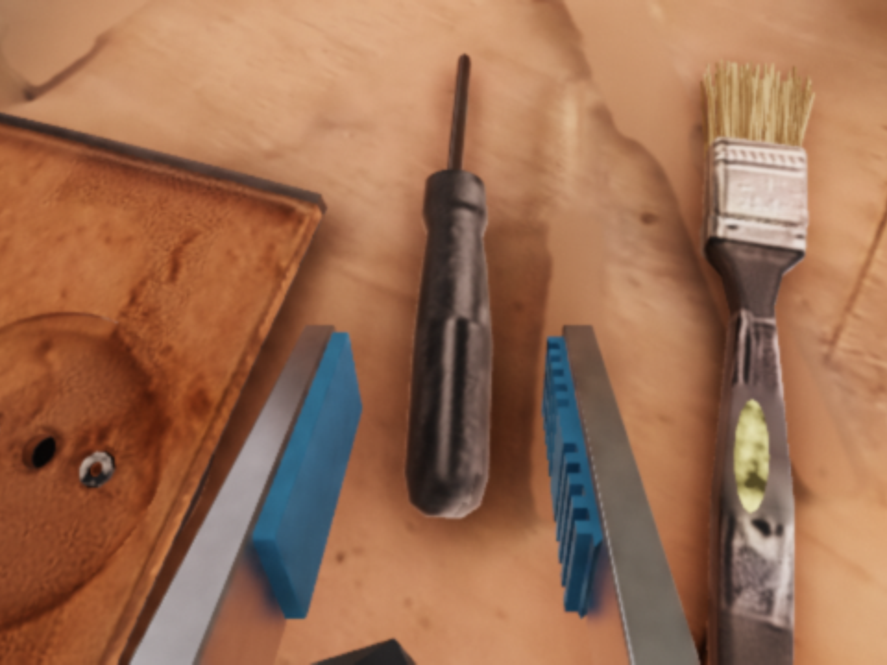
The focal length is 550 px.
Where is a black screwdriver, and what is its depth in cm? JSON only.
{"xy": [464, 459], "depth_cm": 11.6}
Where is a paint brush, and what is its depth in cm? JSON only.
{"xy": [771, 231], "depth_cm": 14.7}
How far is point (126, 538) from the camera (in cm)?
11.7
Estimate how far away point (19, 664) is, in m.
0.11
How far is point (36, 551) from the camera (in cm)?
11.6
